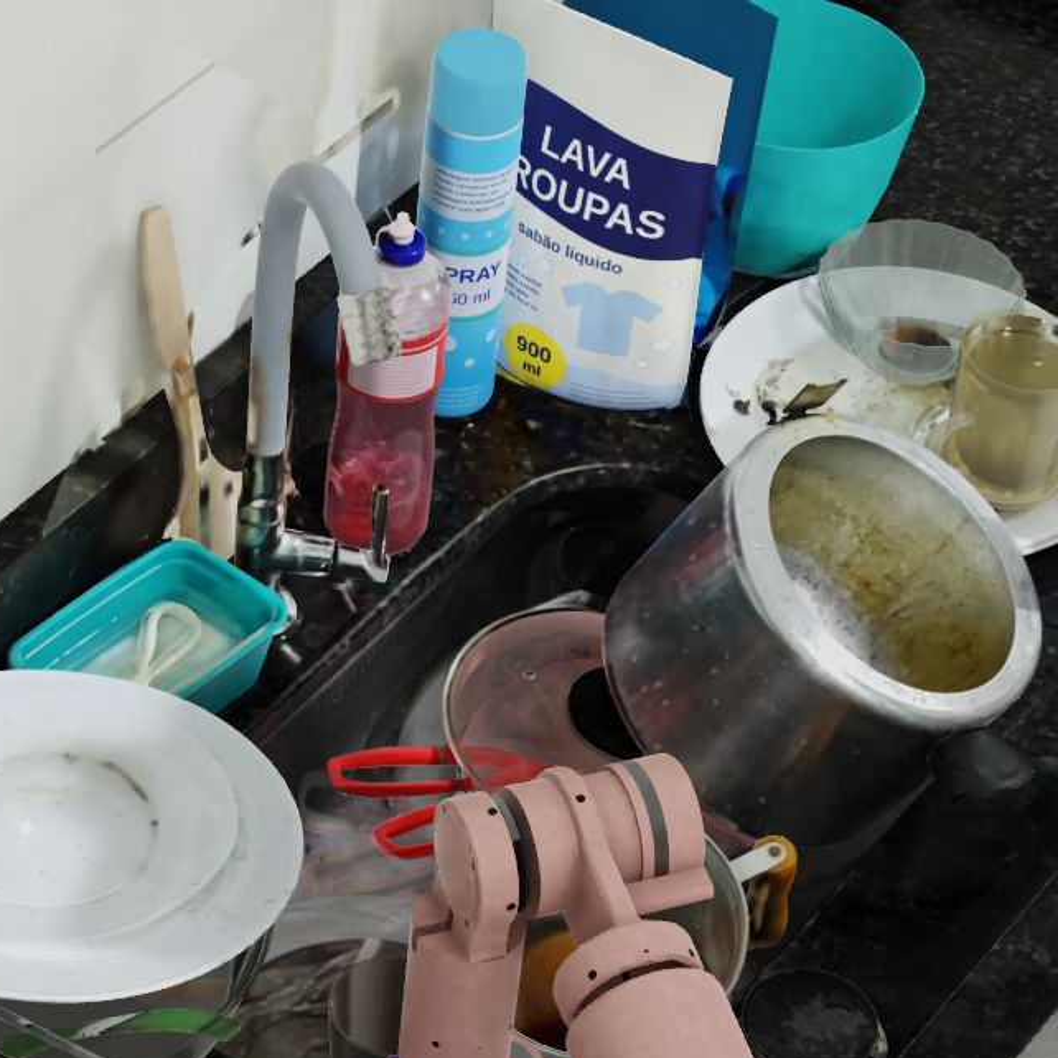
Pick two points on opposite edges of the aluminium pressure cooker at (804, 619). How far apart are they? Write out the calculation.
True size ≈ 22.9 cm
Endpoints: (681, 514), (1005, 791)
Size in pixels = √((1005 - 681)² + (791 - 514)²) = 426 px
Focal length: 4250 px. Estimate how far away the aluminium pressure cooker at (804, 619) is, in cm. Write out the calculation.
Depth = focal length × true size / size in pixels = 4250 × 22.9 / 426 = 228.5 cm
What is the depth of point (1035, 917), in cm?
222.8
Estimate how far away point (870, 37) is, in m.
2.65
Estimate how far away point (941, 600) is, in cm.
240.1
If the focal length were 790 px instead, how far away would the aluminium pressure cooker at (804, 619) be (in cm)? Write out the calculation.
Depth = focal length × true size / size in pixels = 790 × 22.9 / 426 = 42.5 cm
